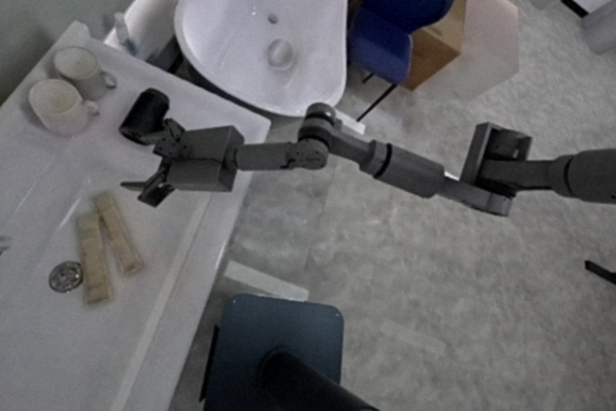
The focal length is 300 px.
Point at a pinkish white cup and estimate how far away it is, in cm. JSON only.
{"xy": [57, 117], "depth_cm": 58.7}
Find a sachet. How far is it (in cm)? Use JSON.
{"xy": [117, 239], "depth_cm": 73.1}
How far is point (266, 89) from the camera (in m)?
1.680
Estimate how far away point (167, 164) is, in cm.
47.1
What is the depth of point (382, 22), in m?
1.719
